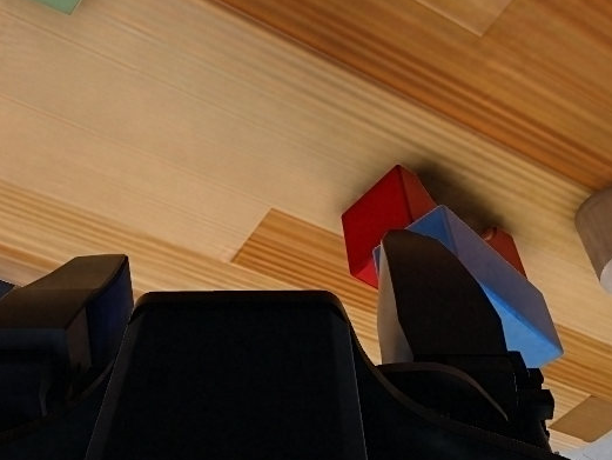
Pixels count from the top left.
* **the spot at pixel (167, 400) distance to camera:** 91 mm
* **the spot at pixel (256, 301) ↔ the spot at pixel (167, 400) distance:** 21 mm
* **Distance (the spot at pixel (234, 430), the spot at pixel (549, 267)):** 263 mm
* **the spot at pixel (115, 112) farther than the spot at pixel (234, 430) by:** 177 mm
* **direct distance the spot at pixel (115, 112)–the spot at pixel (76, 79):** 16 mm
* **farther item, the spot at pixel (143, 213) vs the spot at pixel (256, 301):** the spot at pixel (143, 213)
